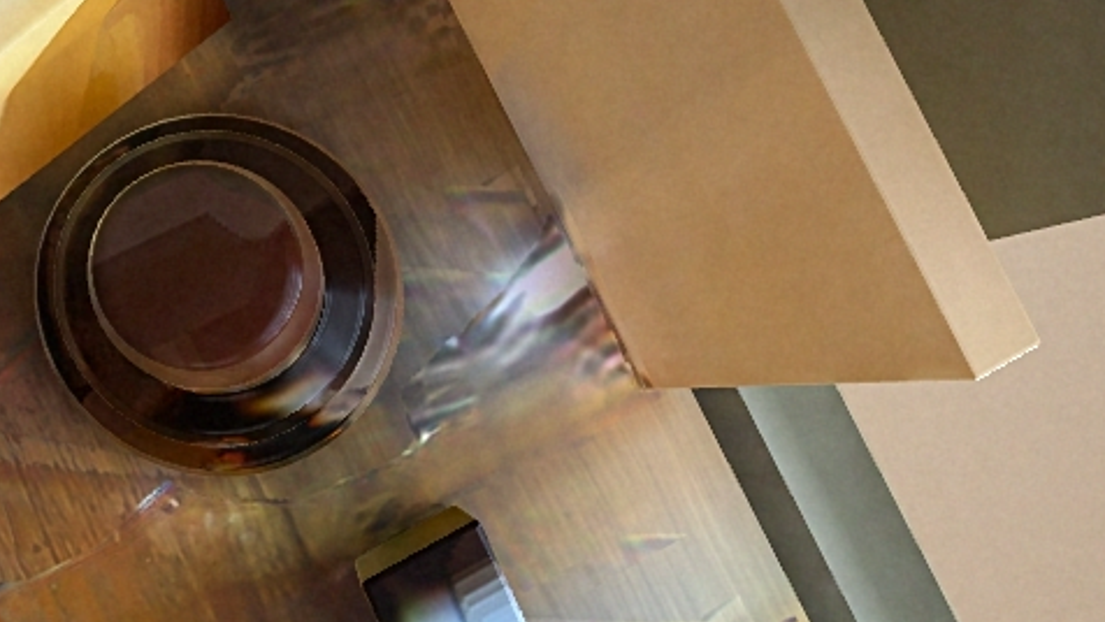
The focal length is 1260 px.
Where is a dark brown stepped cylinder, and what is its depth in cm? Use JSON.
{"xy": [219, 286], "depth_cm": 36.8}
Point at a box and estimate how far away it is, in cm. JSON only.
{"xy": [421, 569], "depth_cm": 42.9}
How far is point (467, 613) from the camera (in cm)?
42.9
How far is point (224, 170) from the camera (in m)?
0.375
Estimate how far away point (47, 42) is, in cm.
37.8
